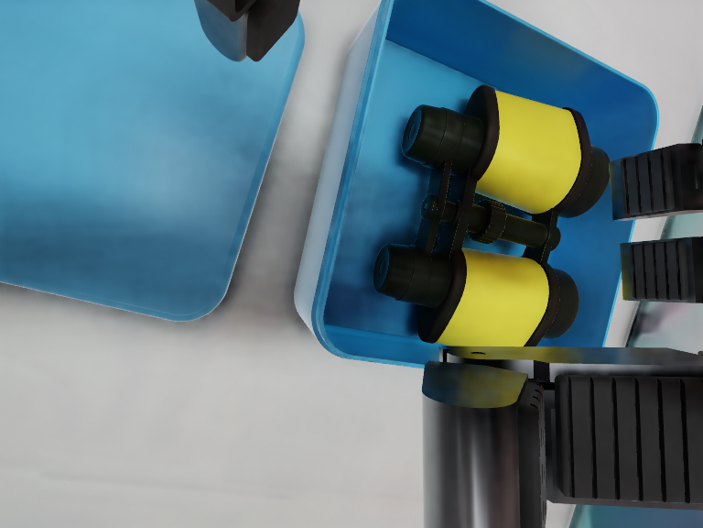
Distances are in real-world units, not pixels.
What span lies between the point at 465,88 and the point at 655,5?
0.639 feet

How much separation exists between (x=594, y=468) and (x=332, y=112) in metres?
0.211

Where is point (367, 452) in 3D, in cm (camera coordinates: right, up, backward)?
(1.1, -12.9, -25.3)

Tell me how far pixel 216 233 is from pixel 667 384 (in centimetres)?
18.7

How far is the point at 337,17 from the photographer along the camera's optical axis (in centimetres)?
21.9

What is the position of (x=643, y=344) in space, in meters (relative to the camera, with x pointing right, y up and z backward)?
(0.241, -0.066, -0.306)

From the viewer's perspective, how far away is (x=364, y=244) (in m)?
0.235

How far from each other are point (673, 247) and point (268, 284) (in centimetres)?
18.7

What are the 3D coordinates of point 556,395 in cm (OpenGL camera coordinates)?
(3.7, -2.3, -6.6)

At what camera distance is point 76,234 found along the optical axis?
177 mm

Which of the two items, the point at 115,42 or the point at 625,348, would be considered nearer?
the point at 625,348

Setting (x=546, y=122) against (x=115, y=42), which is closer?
(x=115, y=42)

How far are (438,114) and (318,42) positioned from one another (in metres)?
0.084

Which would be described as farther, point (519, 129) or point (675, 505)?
point (519, 129)

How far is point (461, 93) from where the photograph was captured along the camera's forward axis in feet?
0.807

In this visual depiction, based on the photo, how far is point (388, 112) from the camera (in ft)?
0.759

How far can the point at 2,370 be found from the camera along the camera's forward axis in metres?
0.185

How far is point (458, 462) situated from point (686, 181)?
136 mm

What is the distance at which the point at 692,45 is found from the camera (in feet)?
1.021

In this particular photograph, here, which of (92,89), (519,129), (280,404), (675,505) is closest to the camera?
(675,505)

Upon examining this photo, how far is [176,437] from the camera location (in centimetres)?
21.4

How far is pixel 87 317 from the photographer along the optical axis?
0.637 feet

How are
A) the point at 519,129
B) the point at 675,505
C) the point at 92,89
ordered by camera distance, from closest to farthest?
the point at 675,505, the point at 92,89, the point at 519,129
